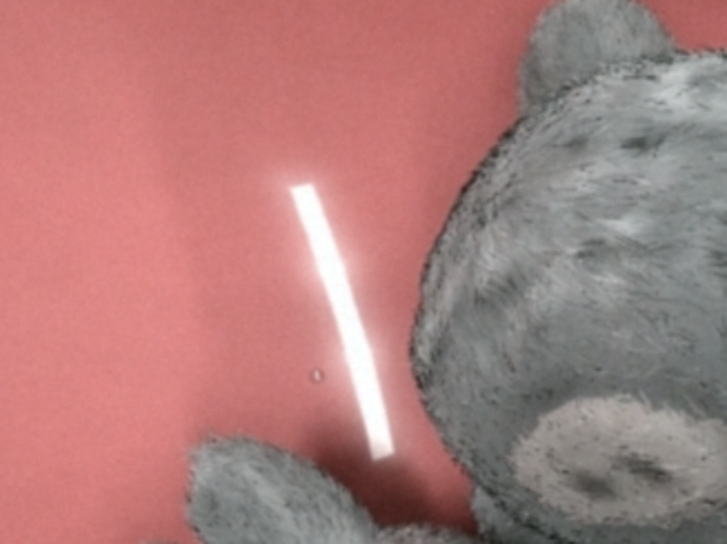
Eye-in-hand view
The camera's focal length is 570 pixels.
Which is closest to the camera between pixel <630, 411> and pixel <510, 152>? Pixel <630, 411> is closer.
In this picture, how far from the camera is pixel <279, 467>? Somewhere near 10.0 centimetres.
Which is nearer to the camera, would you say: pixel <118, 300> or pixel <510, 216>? Pixel <510, 216> is in front.
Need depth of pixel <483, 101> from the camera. The depth is 13.5 centimetres.
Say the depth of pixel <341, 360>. Its depth is about 13.5 centimetres.
